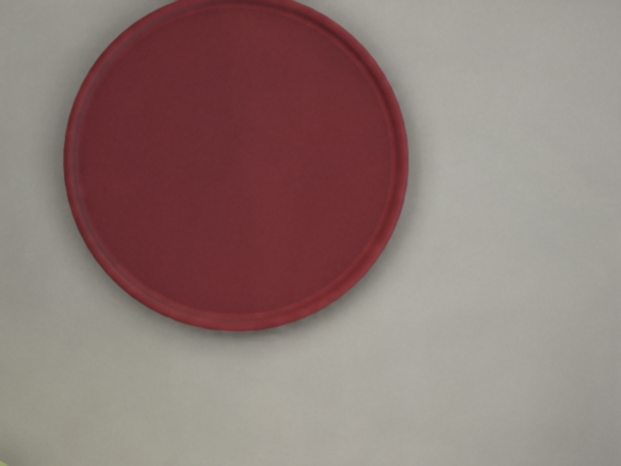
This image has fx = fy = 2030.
[request] Under 300 mm from the camera, the spot at pixel (336,269)? Yes or no?
[reply] no
[request] what depth is the spot at pixel (168,233) at
[reply] Approximately 525 mm.
[request] Say whether the red round coaster @ (198,103) is located less than 1000 mm from the camera that shot this. Yes or no?
[reply] yes
[request] Distance from the red round coaster @ (198,103) to the spot at pixel (336,269)?
[reply] Somewhere around 56 mm.
[request] How far away does the spot at pixel (339,234) sit from the point where this was shot?
[reply] 527 mm.
[request] Give me the range from the camera to the spot at pixel (370,106).
[reply] About 532 mm.
[request] how far away is the spot at pixel (339,234) from the spot at pixel (330,148)
[reply] Close to 23 mm.
[request] Can you measure the spot at pixel (116,184) to the spot at pixel (370,106)?
[reply] Approximately 69 mm.
